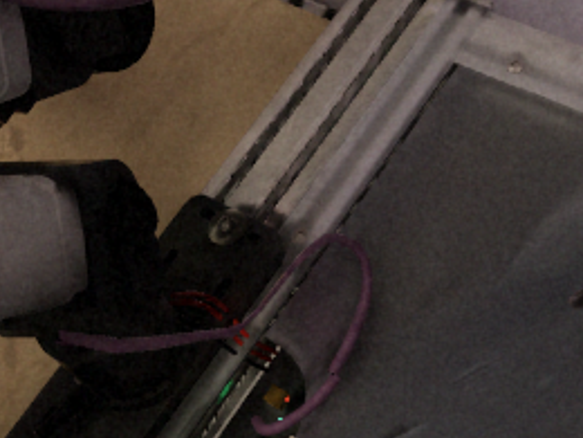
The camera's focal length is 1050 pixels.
What distance separates the spot at pixel (229, 358) from the camera? Give it in cm. Leave out the unit. 58.6
Q: distance between the spot at pixel (209, 210) and the spot at pixel (328, 434)? Give it in cm. Leave out the unit. 15.5
Check if the spot at pixel (272, 97) is closer to camera than the spot at pixel (328, 434). (Y/N) N.
Tell me whether the spot at pixel (45, 32) is closer to the camera than the spot at pixel (384, 88). (Y/N) Y.
Please tell me the depth of the spot at pixel (209, 210) as seen from the camera. Give it in cm. Leave out the unit. 62.1
Compute the norm of the vector from the spot at pixel (384, 88) to the spot at pixel (45, 32). Give it in cm. Leave out the unit. 26.0
How far into the scene is the spot at pixel (189, 427), counting from the camera? Give it in cm. Leave out the unit. 57.1
